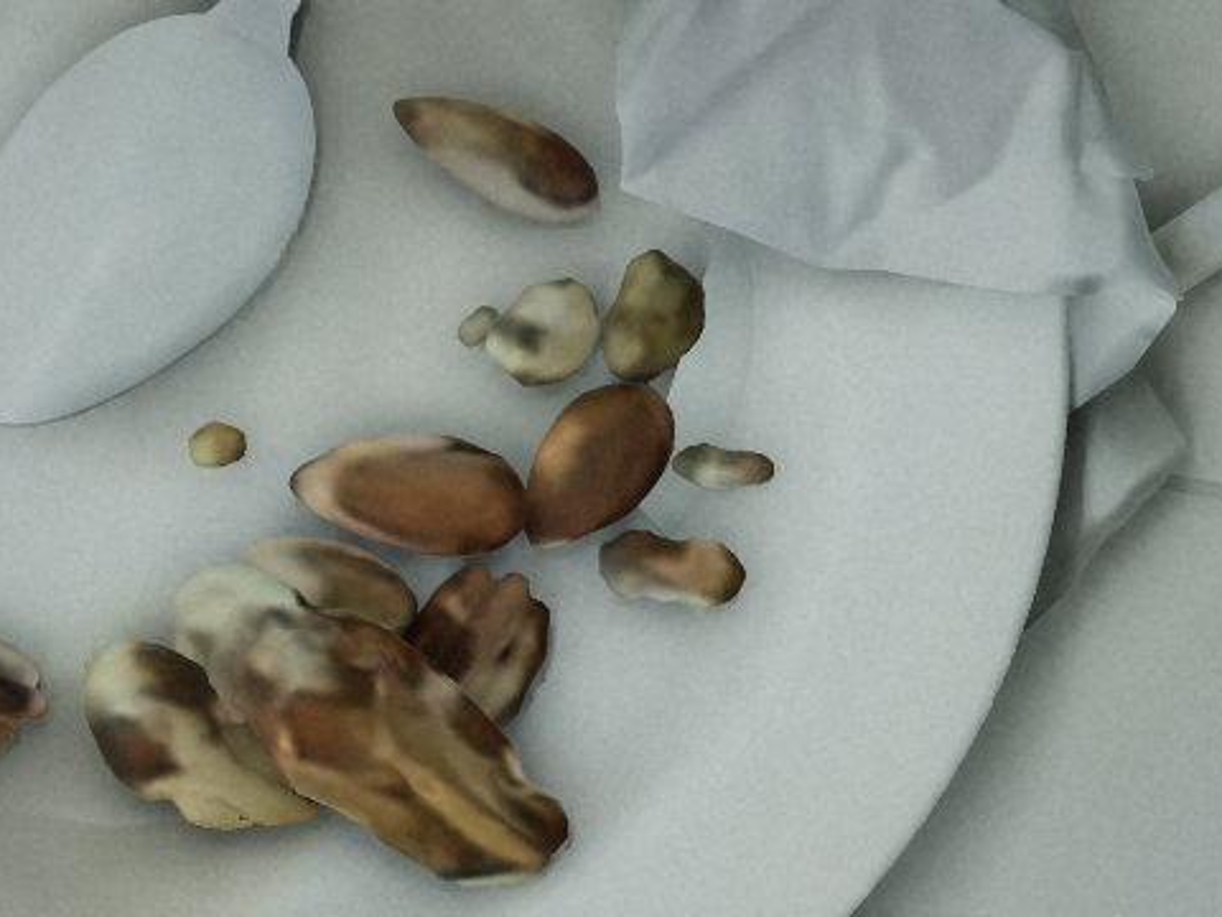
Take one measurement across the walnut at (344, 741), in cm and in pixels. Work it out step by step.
True span ≈ 2.0 cm
Opposite edges: (295, 791), (427, 659)
Span in pixels = √((427 - 295)² + (791 - 659)²) = 187 px
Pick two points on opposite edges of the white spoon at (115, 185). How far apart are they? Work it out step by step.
True span ≈ 3.4 cm
Opposite edges: (34, 104), (240, 310)
Span in pixels = √((240 - 34)² + (310 - 104)²) = 291 px
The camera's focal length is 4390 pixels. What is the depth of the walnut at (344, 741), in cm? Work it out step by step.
Distance from the camera = focal length × true span / span in pixels = 4390 × 2.0 / 187 = 47.0 cm
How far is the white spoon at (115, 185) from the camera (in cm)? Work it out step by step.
Distance from the camera = focal length × true span / span in pixels = 4390 × 3.4 / 291 = 51.3 cm
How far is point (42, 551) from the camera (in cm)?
49.0
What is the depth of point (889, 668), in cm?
47.6
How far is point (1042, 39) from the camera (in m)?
0.486
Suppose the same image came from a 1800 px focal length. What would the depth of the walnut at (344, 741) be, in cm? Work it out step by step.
Distance from the camera = focal length × true span / span in pixels = 1800 × 2.0 / 187 = 19.3 cm
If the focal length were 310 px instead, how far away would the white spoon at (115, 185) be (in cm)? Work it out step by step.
Distance from the camera = focal length × true span / span in pixels = 310 × 3.4 / 291 = 3.6 cm
